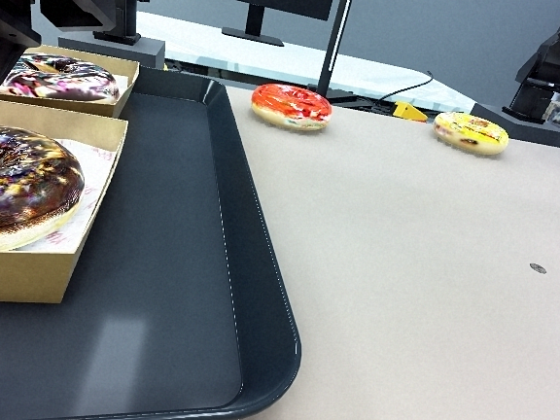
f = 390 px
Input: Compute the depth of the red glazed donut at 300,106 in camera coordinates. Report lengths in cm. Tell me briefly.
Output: Looks like 41.1 centimeters.
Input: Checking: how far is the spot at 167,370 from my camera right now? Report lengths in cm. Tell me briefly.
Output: About 14.6 centimeters.
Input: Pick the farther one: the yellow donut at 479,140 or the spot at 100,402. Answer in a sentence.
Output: It's the yellow donut at 479,140.
